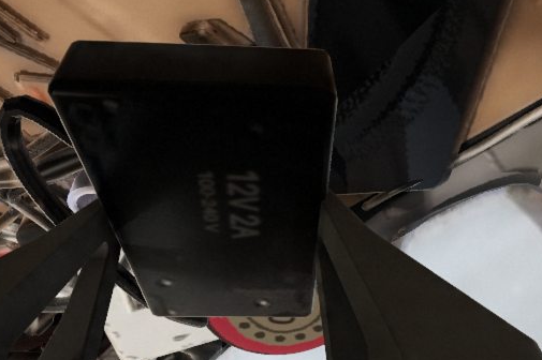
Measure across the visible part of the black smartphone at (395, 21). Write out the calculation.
Actual span ≈ 7.7 cm
Opposite edges: (307, 19), (502, 25)
Span in pixels = sqrt((502 - 307)^2 + (25 - 19)^2) = 195 px
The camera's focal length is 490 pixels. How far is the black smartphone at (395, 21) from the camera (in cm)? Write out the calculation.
Distance = focal length * actual span / span in pixels = 490 * 7.7 / 195 = 19.3 cm
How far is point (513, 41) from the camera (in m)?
0.208
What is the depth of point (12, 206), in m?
0.256
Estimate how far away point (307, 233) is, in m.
0.128
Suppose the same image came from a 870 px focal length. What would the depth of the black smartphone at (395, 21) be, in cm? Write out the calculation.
Distance = focal length * actual span / span in pixels = 870 * 7.7 / 195 = 34.4 cm
